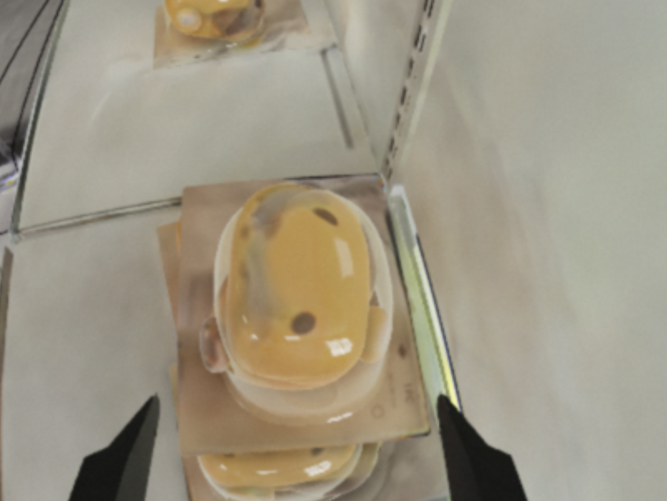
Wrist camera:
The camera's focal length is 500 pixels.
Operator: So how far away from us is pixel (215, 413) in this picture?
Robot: 22.3 cm.
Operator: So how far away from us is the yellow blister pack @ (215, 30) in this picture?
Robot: 44.7 cm.
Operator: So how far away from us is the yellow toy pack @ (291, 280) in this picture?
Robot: 18.7 cm.
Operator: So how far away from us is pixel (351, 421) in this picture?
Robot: 22.6 cm.
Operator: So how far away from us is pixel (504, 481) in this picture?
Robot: 10.9 cm.
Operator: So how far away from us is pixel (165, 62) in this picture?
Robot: 45.5 cm.
